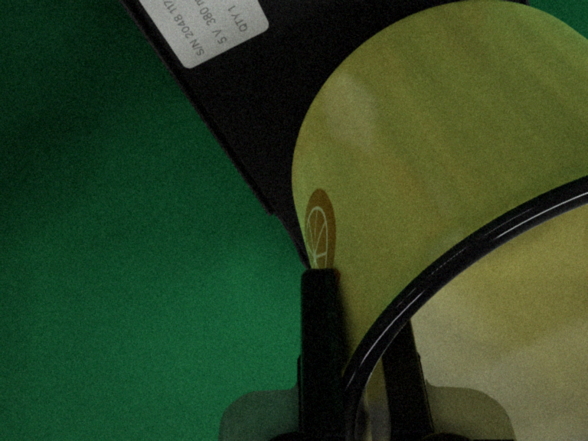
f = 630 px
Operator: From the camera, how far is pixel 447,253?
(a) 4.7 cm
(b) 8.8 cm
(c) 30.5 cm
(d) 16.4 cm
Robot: b
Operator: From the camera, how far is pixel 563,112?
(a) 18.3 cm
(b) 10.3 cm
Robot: b
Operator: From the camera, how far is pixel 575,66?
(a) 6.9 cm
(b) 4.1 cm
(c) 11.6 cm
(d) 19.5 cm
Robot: c
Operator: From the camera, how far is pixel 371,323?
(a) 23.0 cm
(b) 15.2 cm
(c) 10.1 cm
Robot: c
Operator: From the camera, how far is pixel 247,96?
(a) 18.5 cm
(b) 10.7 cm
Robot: a
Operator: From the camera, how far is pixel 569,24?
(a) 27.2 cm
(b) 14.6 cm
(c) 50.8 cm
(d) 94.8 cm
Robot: a
